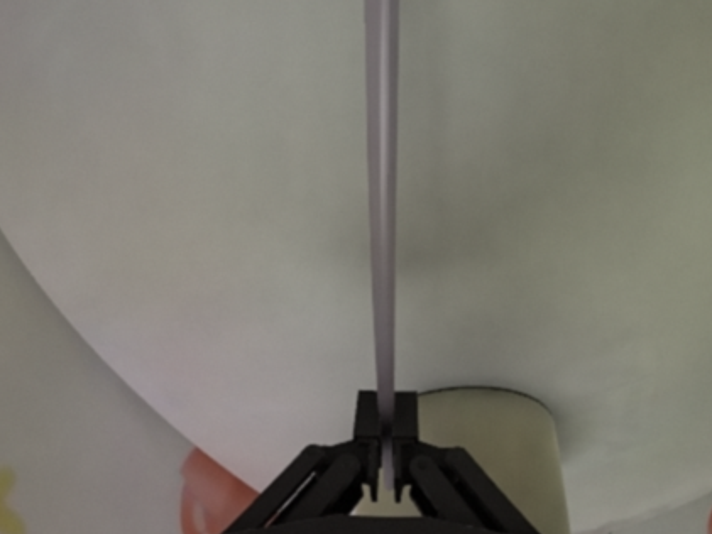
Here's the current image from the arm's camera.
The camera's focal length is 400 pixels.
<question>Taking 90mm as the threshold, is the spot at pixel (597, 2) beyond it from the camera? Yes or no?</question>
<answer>Yes.</answer>
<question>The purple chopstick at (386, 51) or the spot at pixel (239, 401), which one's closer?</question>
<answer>purple chopstick at (386, 51)</answer>
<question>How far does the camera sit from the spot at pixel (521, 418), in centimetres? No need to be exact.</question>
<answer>24</answer>
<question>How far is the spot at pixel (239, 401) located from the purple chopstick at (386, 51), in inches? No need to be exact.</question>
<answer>11</answer>
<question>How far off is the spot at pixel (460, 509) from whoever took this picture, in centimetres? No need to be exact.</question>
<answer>9</answer>
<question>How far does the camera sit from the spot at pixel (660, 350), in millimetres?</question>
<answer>224</answer>
